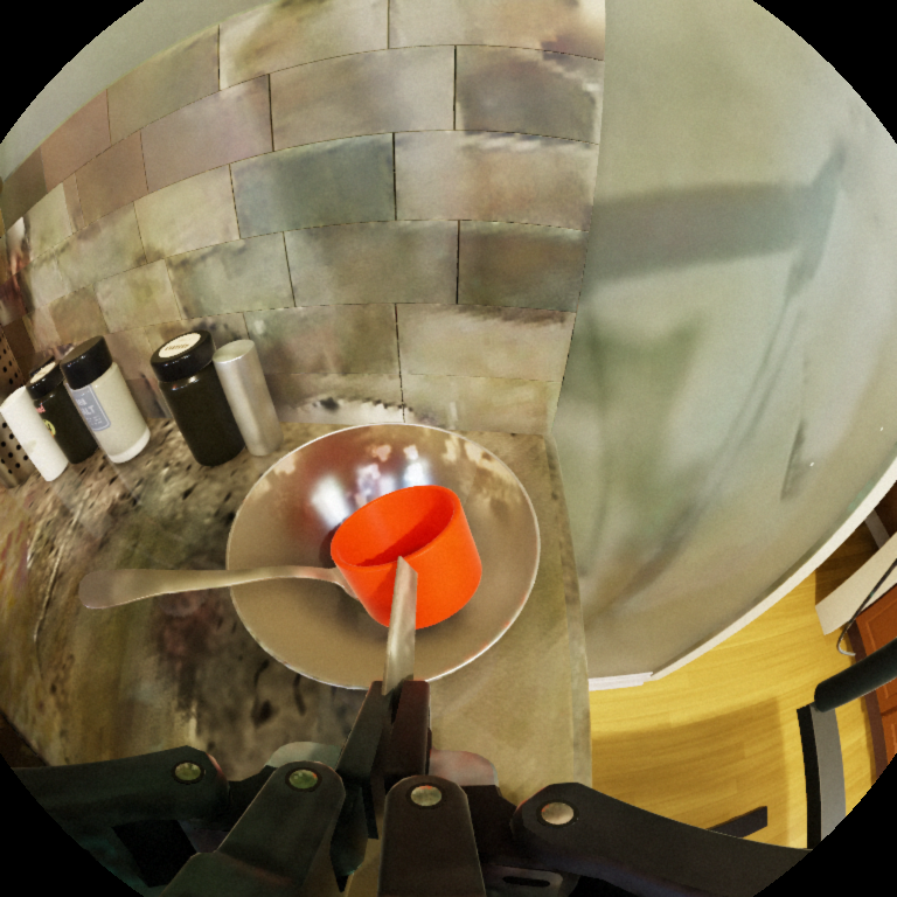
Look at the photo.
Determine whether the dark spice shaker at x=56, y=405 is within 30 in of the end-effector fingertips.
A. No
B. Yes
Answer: B
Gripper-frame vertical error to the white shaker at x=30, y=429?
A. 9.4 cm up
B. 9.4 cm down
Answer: A
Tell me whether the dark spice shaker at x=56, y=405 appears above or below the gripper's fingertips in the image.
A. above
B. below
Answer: A
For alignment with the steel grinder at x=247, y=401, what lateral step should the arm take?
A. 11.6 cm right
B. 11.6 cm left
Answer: B
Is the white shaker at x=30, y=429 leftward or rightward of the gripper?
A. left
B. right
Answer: A
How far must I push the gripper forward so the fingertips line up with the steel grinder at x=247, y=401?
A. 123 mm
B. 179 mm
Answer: A
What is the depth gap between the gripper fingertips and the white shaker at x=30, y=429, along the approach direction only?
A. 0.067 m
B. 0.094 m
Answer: B
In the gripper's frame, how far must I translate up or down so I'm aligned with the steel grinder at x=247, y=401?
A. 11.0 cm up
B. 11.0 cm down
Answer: A
